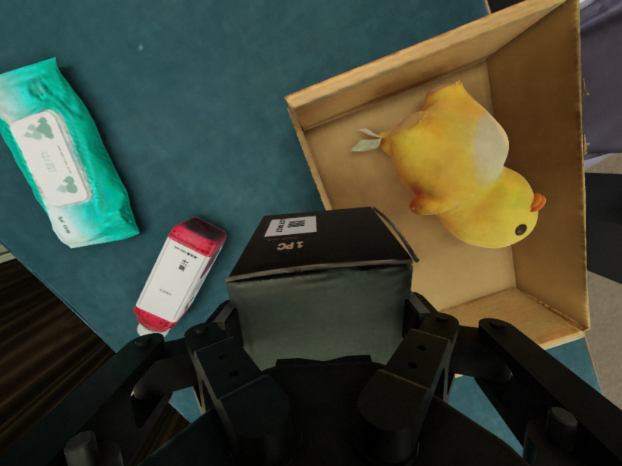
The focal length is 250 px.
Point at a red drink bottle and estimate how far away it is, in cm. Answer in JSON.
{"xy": [183, 258], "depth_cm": 31.0}
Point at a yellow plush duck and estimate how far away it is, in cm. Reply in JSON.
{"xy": [501, 202], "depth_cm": 26.6}
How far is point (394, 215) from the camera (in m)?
0.366
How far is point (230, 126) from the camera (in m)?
0.324
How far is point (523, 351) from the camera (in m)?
0.080
